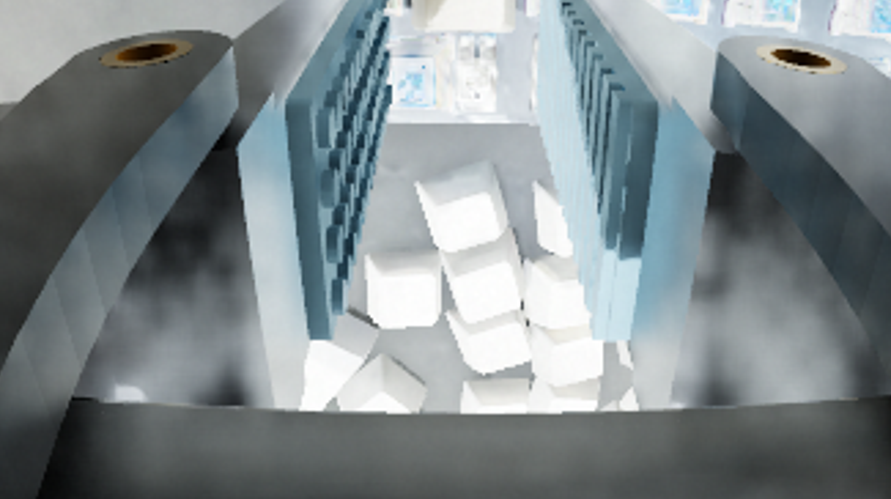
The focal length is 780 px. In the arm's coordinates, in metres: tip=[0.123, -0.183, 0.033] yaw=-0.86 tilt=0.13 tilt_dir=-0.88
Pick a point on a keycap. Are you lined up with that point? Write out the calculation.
Keycap: at (448, 198)
Where the gripper would land: (450, 16)
Gap right in the picture ≈ 0.004 m
Gap up in the picture ≈ -0.048 m
Picture right, in the arm's axes = (cos(yaw), sin(yaw)) = (cos(-0.86), sin(-0.86)) = (0.652, -0.758)
Picture up, in the arm's axes = (-sin(yaw), cos(yaw)) = (0.758, 0.652)
Move = gap right × picture right + gap up × picture up = 0.004 × (0.652, -0.758) + (-0.048) × (0.758, 0.652) = (-0.034, -0.034) m
Goal = tip + move = (0.123, -0.183) + (-0.034, -0.034) = (0.089, -0.217) m
Distance to move = √((-0.034)² + (-0.034)²) = 0.048 m
Lined up (within 0.02 m)? 0.048 ≥ 0.02, so no
